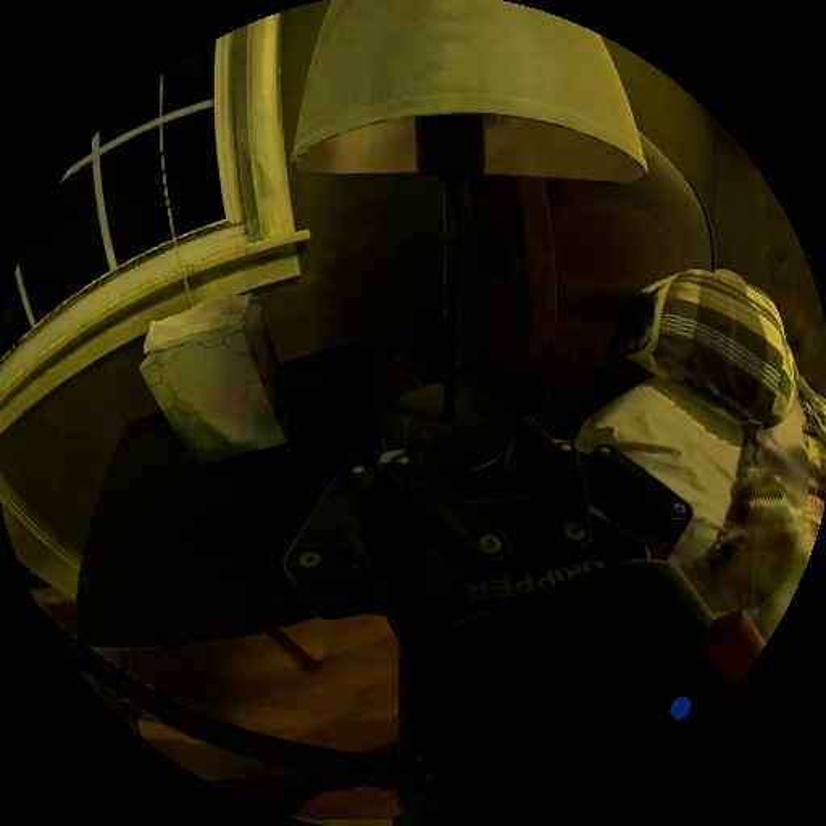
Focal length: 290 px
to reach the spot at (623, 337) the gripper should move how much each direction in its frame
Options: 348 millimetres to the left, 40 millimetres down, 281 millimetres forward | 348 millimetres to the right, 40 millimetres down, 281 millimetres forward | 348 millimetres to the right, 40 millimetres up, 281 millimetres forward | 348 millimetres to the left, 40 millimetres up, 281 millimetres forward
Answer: 348 millimetres to the right, 40 millimetres up, 281 millimetres forward
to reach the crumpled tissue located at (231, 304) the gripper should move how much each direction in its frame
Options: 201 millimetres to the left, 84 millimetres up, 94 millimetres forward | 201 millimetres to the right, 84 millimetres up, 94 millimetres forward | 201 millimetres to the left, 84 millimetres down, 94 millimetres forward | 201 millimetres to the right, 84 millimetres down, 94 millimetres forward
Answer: 201 millimetres to the left, 84 millimetres up, 94 millimetres forward
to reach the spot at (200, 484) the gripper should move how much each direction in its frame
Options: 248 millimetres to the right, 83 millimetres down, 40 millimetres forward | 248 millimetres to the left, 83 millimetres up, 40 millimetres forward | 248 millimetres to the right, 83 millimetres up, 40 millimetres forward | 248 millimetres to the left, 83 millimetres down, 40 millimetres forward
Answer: 248 millimetres to the left, 83 millimetres down, 40 millimetres forward
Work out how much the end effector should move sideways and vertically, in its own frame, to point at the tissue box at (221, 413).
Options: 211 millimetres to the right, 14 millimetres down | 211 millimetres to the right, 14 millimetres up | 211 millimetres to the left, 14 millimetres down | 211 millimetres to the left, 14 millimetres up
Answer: 211 millimetres to the left, 14 millimetres down
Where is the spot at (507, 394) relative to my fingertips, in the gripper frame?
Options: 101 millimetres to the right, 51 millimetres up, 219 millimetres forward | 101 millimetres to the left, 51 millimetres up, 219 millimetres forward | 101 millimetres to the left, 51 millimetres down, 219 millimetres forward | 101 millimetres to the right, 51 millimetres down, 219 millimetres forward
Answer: 101 millimetres to the right, 51 millimetres down, 219 millimetres forward
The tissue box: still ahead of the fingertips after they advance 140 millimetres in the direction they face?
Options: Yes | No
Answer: No
